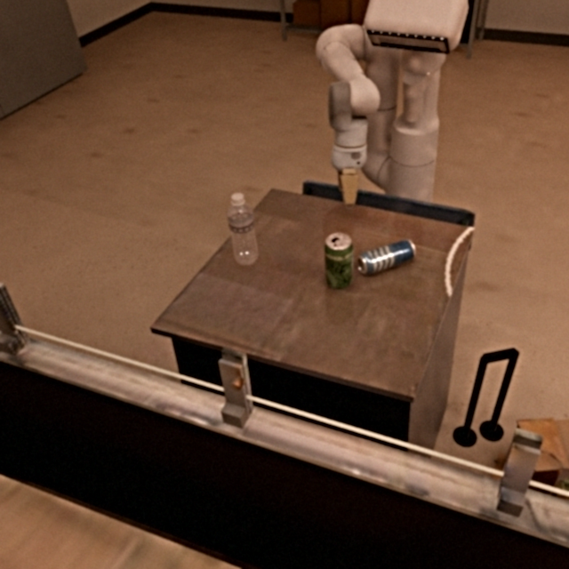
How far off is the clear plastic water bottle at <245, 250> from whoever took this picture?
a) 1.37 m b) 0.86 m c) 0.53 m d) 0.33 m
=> a) 1.37 m
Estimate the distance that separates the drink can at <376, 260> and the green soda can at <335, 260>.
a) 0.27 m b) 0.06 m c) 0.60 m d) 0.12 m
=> d) 0.12 m
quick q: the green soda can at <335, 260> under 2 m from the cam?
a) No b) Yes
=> b) Yes
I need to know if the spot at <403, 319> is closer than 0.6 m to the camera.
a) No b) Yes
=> a) No
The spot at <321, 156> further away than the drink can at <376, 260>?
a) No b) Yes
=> b) Yes
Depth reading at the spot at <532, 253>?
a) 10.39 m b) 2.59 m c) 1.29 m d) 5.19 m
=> b) 2.59 m
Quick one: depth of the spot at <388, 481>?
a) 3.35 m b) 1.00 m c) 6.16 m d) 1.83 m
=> b) 1.00 m
